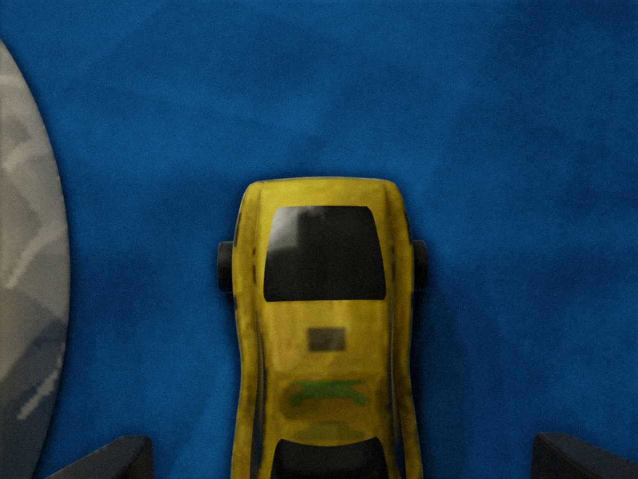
What's the camera depth reading for the point at x=55, y=299, in centimetres? Number only. -> 13.5
Say how far the point at x=569, y=279 is from the yellow toy car seen at x=342, y=281. In centimetres, please. Number only. -> 5.0
Judge whether the yellow toy car seen at x=342, y=281 lies more than 20cm away from the camera. Write 1 for yes and 0 for no. -> 0
